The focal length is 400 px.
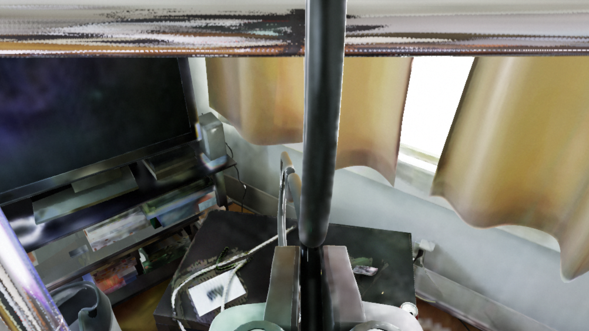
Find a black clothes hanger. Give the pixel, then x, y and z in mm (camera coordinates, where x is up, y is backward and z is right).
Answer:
(328, 103), at (10, -63, 5)

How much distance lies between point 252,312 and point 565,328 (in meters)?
1.967

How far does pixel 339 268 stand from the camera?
0.102 metres

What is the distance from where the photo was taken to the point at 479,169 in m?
1.236

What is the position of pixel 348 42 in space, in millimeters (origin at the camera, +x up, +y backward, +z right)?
(43, -138, 19)

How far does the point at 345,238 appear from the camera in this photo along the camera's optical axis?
1.667 metres

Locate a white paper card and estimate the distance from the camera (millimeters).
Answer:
(202, 300), 1413 millimeters

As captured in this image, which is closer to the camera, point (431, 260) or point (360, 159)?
point (360, 159)

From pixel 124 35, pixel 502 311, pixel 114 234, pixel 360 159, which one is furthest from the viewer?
pixel 114 234

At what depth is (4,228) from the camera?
8.01 inches

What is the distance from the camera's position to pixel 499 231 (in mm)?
1548

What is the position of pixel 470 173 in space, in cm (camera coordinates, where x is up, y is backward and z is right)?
(-2.5, -128.6, 57.2)

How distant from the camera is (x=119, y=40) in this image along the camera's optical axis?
135 millimetres

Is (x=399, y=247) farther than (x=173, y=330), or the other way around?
(x=399, y=247)

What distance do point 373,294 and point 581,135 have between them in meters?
0.831

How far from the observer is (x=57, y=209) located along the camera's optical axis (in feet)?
5.416

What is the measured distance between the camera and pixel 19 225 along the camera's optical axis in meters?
1.595

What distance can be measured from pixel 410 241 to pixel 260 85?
0.894 meters

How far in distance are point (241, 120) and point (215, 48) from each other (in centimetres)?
165.8

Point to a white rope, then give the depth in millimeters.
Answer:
[187,280], 1469 millimeters
